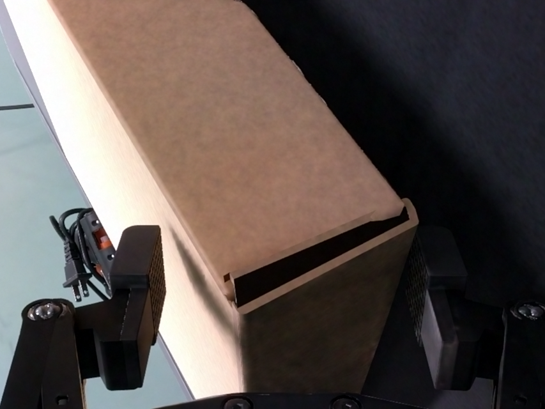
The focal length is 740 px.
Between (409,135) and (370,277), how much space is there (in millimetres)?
38

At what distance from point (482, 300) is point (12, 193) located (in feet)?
3.526

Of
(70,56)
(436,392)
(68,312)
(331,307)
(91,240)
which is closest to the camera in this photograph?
(68,312)

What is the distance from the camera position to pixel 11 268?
42.14 inches

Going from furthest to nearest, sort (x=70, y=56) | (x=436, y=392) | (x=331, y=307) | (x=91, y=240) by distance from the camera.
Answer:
(x=91, y=240), (x=436, y=392), (x=70, y=56), (x=331, y=307)

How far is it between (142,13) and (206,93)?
0.094ft

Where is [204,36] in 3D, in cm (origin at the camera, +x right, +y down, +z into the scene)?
(-1.5, -3.8, 16.6)

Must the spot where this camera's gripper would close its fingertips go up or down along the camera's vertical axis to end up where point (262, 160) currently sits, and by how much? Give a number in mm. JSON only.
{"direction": "up", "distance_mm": 23}

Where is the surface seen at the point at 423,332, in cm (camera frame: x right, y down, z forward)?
(3.0, 2.6, 14.8)

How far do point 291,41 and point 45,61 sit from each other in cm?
9.5

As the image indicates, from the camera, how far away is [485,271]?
0.539 ft

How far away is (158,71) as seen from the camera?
161 mm

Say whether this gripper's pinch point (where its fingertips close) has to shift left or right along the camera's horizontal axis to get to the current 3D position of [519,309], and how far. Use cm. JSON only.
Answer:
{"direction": "right", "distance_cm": 4.2}

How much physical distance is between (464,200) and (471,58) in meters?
0.034

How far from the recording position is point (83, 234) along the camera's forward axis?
2.130ft

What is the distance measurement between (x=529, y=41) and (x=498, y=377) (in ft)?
0.203

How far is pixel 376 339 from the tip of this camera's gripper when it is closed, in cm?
4.5

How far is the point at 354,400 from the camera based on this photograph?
11.1 centimetres

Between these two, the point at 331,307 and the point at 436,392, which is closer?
the point at 331,307

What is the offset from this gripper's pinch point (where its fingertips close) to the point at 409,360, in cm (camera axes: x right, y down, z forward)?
(3.7, 3.2, 5.8)

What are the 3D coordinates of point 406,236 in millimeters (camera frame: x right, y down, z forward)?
(26, 6, 144)

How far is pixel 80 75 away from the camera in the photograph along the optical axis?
181 millimetres

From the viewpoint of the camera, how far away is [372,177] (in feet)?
0.479

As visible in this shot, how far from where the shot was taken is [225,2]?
0.171 m

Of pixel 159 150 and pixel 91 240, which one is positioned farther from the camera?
pixel 91 240

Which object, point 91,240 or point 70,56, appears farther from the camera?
point 91,240

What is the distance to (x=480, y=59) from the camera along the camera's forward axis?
139 millimetres
